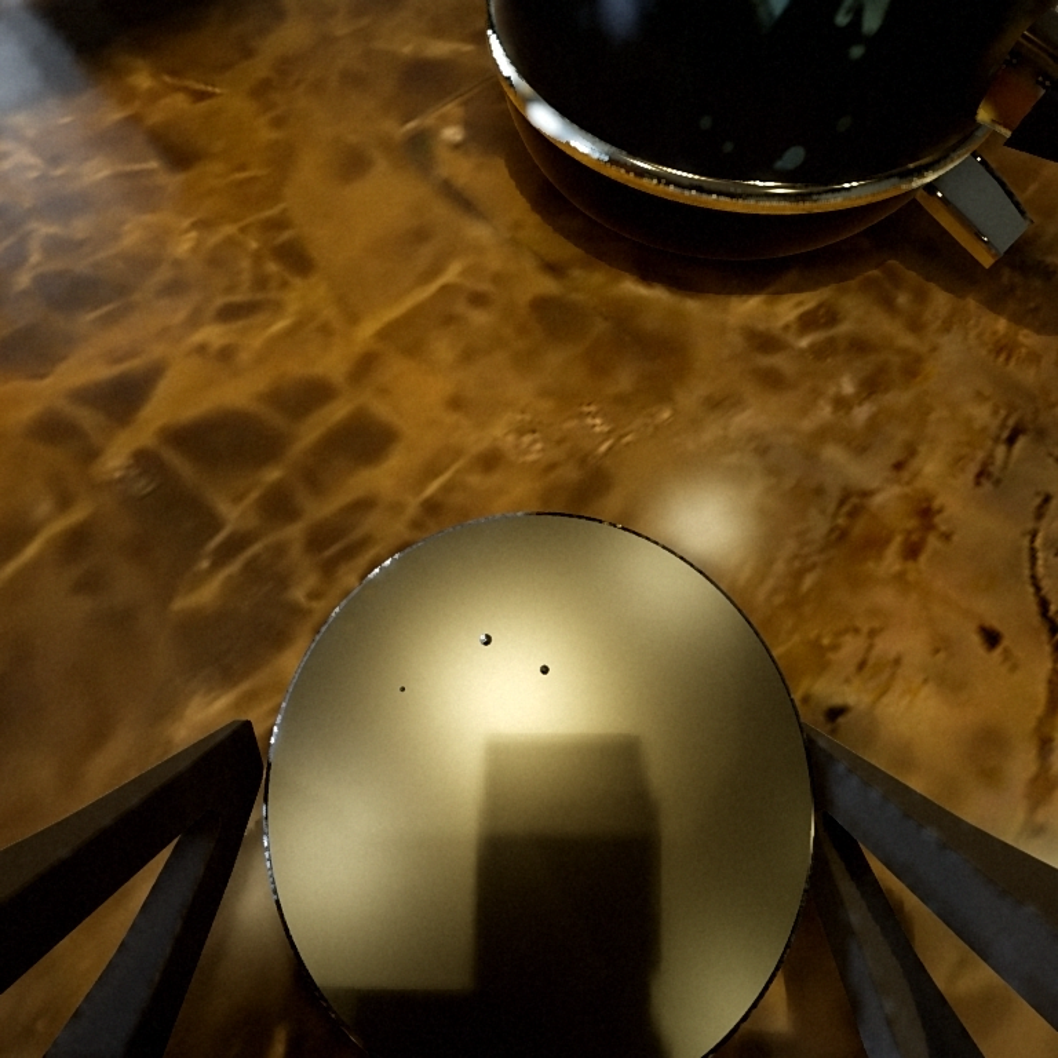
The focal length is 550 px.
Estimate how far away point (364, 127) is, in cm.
19.8
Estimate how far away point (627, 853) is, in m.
0.085
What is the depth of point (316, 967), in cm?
8.1
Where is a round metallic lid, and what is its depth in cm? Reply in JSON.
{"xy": [507, 823], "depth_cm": 8.6}
